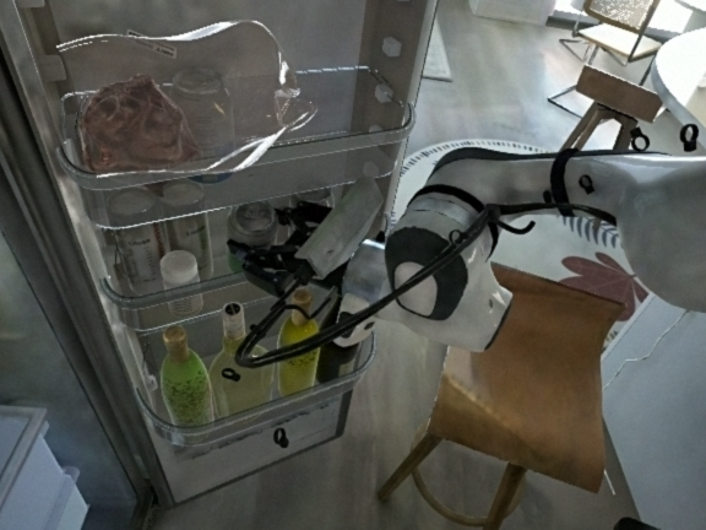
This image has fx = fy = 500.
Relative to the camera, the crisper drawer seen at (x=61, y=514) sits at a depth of 1.021 metres.
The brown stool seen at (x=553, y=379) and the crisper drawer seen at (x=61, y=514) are 1.040 metres apart.
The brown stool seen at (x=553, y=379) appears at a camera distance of 1.072 metres.
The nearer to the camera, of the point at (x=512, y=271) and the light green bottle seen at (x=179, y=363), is the light green bottle seen at (x=179, y=363).
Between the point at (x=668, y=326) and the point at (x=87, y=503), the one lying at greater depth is the point at (x=668, y=326).
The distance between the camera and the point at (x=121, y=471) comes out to 1.119 metres.
